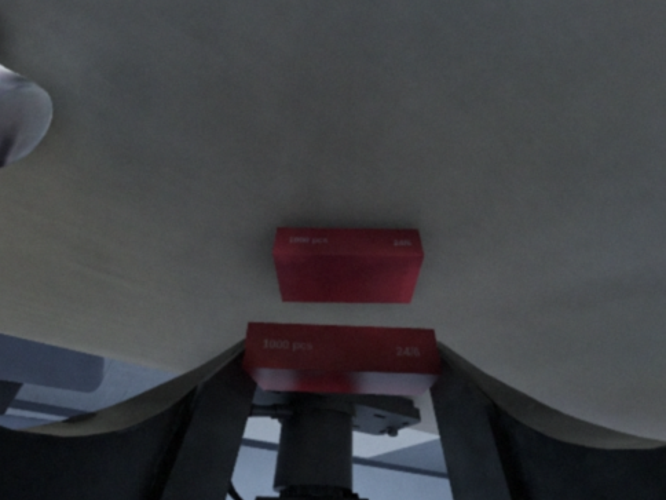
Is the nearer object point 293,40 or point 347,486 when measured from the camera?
point 293,40

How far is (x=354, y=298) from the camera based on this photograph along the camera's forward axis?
0.177 metres

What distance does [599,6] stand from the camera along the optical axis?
0.091 meters

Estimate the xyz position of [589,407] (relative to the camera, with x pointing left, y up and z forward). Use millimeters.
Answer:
(-265, -161, 341)

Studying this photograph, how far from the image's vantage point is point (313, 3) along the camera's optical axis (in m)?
0.095

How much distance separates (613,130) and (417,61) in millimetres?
80

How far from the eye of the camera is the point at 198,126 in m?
0.127

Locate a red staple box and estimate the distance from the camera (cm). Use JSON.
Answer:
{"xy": [332, 371], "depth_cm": 12.0}

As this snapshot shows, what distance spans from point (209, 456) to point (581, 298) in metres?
0.213

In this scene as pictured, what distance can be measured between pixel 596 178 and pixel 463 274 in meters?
0.078

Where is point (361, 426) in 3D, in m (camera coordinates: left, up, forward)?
(-0.030, -0.176, 0.347)

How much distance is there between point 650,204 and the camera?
0.143 m

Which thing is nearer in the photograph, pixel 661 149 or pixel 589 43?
pixel 589 43

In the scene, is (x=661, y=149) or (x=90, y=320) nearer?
(x=661, y=149)

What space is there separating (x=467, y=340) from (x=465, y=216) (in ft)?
0.415

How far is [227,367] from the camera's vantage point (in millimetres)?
107

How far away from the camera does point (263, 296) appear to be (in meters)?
0.211

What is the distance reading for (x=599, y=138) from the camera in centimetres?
12.1
